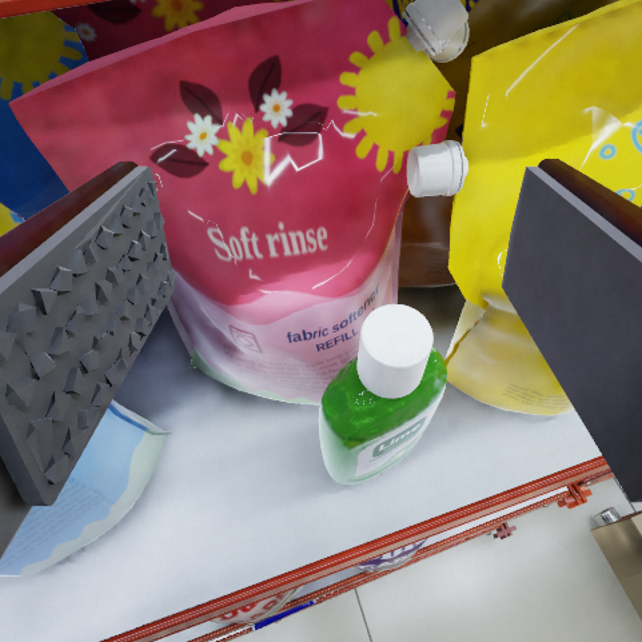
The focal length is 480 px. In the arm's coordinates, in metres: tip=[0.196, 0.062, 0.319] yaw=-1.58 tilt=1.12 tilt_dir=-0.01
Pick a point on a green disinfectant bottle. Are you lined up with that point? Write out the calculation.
Green disinfectant bottle: at (387, 423)
Going straight down, the gripper lands at: (337, 502)
Error right in the image: about 0.024 m
Error up in the image: about 0.014 m
Image right, in the arm's axes = (cos(yaw), sin(yaw)) = (cos(-1.58), sin(-1.58)) = (-0.009, -1.000)
Image up, in the arm's axes = (-sin(yaw), cos(yaw)) = (1.000, -0.009)
Move = error right * image right + error up * image up = 0.024 * (-0.009, -1.000) + 0.014 * (1.000, -0.009) = (0.014, -0.024) m
New position = tip + move = (0.196, 0.062) + (0.014, -0.024) = (0.210, 0.038) m
Length of the move = sqrt(0.014^2 + (-0.024)^2) = 0.028 m
Lined up (within 0.02 m)? 0.028 >= 0.02, so no
